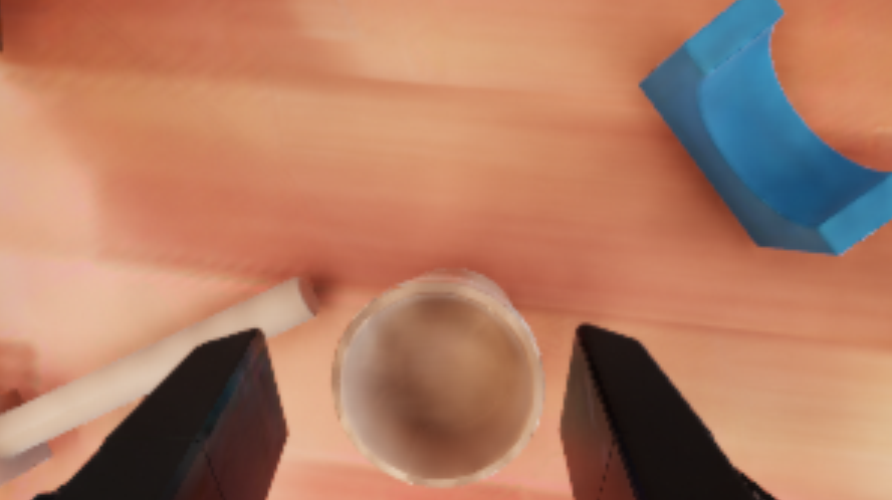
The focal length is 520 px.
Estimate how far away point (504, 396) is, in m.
0.12
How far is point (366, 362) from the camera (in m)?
0.12
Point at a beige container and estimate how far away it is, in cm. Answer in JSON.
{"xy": [444, 350], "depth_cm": 13.0}
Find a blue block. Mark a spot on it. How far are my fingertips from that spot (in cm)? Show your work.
Where the fingertips would meet: at (415, 397), depth ≈ 9.1 cm
Blue block: at (721, 100), depth ≈ 12.5 cm
Forward = object depth - fingertip depth = 12.5 - 9.1 = 3.4 cm
Right of the fingertips ≈ 7.1 cm
Down from the fingertips ≈ -6.4 cm
Straight-line distance = √(forward² + right² + down²) = √(3.4² + 7.1² + (-6.4)²) = 10.1 cm
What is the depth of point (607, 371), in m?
0.07
